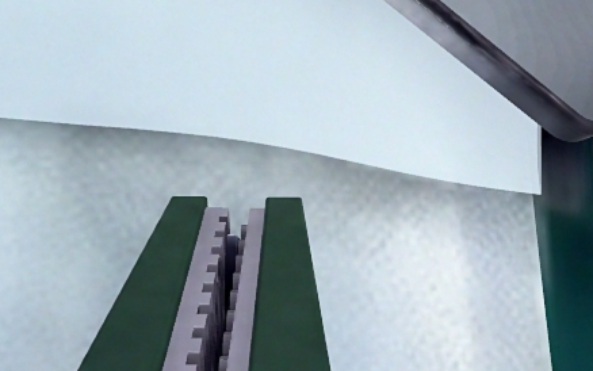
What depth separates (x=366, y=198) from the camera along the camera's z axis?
0.503 feet

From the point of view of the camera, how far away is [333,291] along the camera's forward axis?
147 mm

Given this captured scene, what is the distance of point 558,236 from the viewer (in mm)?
172

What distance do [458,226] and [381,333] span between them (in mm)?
29

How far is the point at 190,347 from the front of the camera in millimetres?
72

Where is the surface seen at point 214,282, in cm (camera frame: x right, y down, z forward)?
(-0.9, 1.1, 8.3)

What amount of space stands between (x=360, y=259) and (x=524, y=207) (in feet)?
0.139

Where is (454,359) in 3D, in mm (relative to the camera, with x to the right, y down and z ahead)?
(32, 35, 154)

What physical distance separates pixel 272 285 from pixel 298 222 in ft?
0.049

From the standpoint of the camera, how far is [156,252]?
87 millimetres

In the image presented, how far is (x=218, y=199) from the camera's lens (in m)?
0.142

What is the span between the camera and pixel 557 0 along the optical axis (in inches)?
6.40

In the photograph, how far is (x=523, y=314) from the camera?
0.532ft

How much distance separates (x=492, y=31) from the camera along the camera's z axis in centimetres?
15.5

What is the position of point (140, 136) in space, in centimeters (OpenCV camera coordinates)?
(-2.8, -0.9, 13.9)
